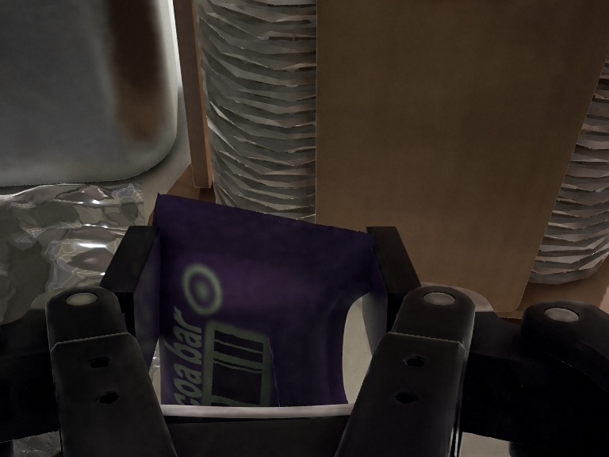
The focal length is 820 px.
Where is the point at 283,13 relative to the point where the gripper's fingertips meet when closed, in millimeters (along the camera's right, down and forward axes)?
(2, -80, 89)

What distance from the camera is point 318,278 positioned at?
16.9 centimetres

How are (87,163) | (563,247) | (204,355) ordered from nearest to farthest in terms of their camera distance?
(204,355) → (563,247) → (87,163)

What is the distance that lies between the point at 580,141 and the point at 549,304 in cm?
20.0

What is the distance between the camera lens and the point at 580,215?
349 mm

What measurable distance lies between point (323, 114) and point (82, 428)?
0.695 ft

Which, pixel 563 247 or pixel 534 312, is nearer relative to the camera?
pixel 534 312

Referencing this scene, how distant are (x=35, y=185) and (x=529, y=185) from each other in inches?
11.13

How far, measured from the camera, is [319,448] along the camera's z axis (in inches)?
4.01

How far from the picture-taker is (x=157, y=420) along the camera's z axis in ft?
0.310

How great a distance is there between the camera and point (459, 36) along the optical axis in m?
0.263

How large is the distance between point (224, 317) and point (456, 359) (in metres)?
0.068

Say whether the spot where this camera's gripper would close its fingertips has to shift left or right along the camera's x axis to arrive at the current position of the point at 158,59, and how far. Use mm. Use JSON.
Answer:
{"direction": "left", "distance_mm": 68}

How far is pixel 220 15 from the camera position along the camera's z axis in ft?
0.934

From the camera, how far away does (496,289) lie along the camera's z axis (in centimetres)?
36.3

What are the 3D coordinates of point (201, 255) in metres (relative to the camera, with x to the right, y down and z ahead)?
(-0.022, 0.006, 0.173)

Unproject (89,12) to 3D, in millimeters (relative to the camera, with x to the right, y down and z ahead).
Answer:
(-100, -100, 378)

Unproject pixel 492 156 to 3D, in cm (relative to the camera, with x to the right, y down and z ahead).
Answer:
(6.8, -2.6, 30.2)

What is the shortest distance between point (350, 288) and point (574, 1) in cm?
13.4

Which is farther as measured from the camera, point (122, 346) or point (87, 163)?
point (87, 163)

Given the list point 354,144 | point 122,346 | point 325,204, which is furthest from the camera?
point 325,204

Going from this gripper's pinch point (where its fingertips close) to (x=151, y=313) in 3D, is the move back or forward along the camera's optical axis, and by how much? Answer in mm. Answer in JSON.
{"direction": "back", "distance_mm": 21}

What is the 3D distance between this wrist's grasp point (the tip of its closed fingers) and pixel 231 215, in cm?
1.8

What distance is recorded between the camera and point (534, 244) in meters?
0.338

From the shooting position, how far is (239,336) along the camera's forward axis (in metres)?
0.168

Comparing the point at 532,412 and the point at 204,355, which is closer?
the point at 532,412

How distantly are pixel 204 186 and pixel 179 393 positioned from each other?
252 mm
